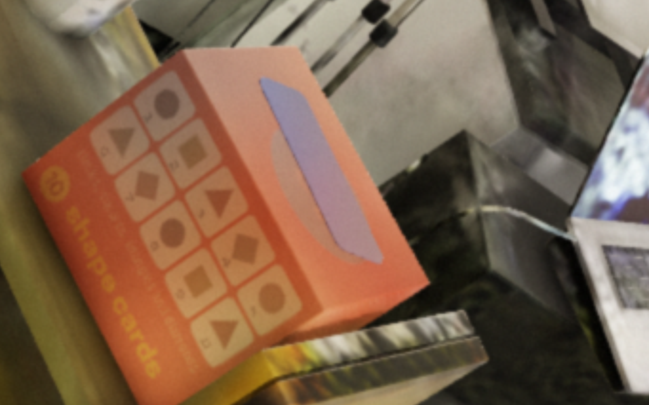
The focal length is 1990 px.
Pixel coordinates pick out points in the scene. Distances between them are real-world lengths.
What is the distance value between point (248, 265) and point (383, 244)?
0.251ft

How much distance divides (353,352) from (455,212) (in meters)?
1.58

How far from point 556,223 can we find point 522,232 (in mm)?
107

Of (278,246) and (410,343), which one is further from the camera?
(410,343)

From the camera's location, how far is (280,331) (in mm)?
817

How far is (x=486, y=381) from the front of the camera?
2480 mm

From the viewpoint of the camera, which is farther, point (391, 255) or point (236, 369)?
point (391, 255)

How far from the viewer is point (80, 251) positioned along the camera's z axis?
2.839 ft

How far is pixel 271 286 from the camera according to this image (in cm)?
81.8

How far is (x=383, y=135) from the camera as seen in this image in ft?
8.81

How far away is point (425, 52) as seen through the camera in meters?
2.69

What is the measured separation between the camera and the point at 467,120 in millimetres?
2584

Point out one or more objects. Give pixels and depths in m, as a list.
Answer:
- silver laptop (617,212): 2.490 m
- red box (204,204): 0.831 m

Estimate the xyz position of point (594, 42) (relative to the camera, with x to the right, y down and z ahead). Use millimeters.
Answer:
(377, -223, 2763)

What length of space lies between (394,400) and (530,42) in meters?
1.70

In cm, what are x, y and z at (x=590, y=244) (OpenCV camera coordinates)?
(32.5, 5.1, 242.9)

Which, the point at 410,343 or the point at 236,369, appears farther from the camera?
the point at 410,343

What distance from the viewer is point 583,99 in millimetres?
2636
